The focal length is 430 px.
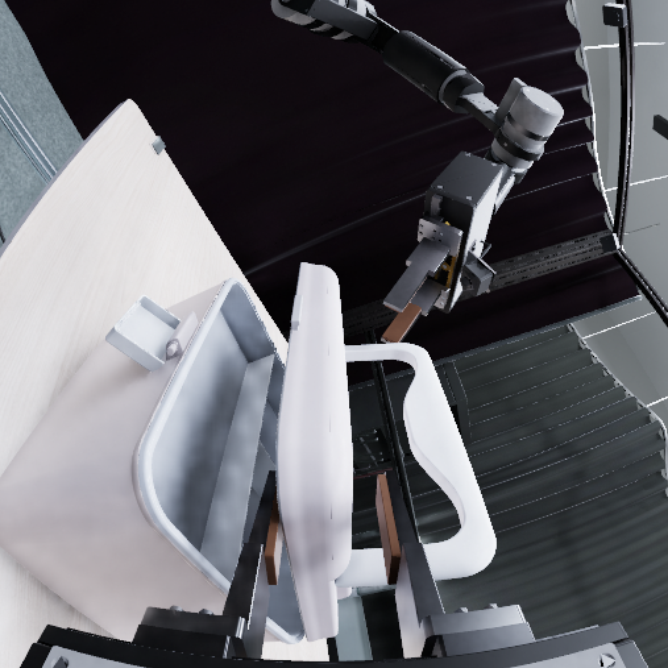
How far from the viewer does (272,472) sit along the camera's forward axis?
0.16 m

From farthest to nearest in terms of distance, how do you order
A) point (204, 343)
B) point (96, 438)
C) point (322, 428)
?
1. point (204, 343)
2. point (96, 438)
3. point (322, 428)

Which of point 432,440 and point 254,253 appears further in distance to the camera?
point 254,253

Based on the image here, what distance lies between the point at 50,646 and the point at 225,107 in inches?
67.00

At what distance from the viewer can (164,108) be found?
4.588ft

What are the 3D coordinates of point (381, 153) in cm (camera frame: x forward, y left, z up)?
(166.5, -19.4, 74.1)

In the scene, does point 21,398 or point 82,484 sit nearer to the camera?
point 82,484

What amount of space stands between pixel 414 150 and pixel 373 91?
0.31 m

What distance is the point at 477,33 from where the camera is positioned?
1.39 metres

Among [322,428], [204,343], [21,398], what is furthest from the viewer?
[204,343]

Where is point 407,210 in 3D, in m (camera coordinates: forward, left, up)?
(1.842, -0.324, 0.548)

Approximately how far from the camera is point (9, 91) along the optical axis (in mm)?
965

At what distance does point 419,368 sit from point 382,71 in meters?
1.56

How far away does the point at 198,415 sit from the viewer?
24.2cm

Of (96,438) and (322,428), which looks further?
(96,438)

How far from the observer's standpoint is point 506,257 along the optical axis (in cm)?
191.5

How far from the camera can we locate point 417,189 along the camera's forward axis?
5.702 ft

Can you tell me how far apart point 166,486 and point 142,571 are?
0.04 metres

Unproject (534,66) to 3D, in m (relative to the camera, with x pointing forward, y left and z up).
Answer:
(1.478, -0.852, 1.158)

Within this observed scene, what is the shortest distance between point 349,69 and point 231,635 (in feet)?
5.73

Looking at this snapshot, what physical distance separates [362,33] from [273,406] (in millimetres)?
529

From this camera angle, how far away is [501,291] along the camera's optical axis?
6.213 ft

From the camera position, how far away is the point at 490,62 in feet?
4.67
